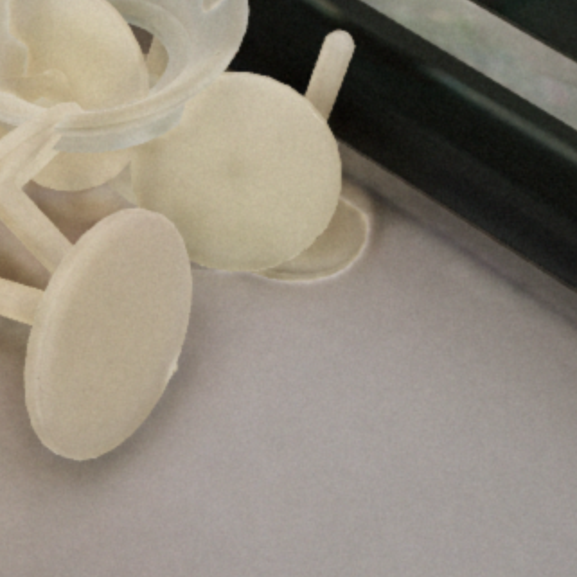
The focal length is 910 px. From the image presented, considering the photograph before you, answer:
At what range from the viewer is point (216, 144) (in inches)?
5.79

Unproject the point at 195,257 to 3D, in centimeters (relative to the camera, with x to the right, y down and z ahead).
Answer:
(-1.6, -0.6, 15.7)

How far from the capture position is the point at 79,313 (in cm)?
11.5

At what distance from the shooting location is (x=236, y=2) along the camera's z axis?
0.14 m

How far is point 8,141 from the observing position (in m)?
0.12

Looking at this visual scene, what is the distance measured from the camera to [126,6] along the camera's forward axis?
158mm

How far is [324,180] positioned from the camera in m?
0.15

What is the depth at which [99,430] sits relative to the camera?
126 mm

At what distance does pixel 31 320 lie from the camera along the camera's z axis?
0.13m

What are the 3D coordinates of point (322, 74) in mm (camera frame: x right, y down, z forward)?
(6, -35, 146)

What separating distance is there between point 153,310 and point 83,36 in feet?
0.16

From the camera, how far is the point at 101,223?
11.6cm

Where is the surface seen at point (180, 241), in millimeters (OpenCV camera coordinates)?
(-16, -7, 133)
